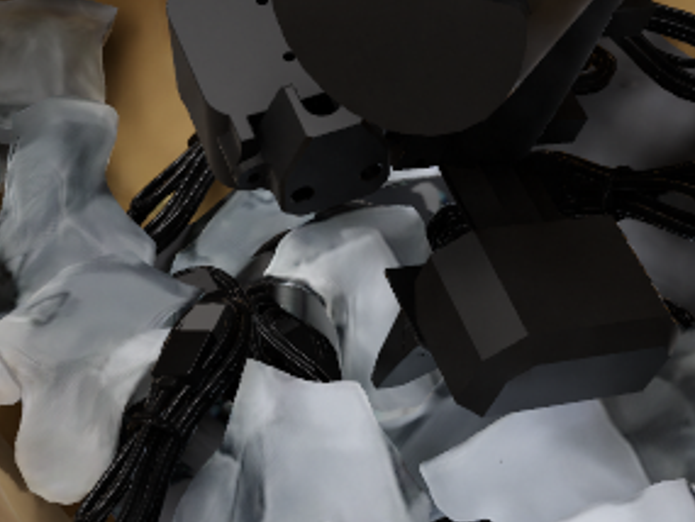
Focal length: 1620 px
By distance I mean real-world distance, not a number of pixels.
Operator: What's the as-the-crow-flies distance from pixel (627, 508) to pixel (340, 447)?
Robot: 0.089 metres
Operator: how far is pixel (98, 50) from pixel (303, 259) in real life
Robot: 0.162 metres
Operator: Looking from the camera, how much further away is pixel (296, 318) than pixel (552, 210)?
Robot: 0.105 metres
Operator: What's the range from the camera to pixel (340, 447)?
Robot: 0.468 metres
Operator: Check if pixel (571, 103) is closer to camera than pixel (303, 259). Reply YES or NO.
Robot: YES
Operator: For pixel (627, 508) and pixel (98, 50), which is farther from the camera?
Robot: pixel (98, 50)
Operator: Estimate the true distance between pixel (571, 103) and pixel (296, 318).
Robot: 0.142 metres
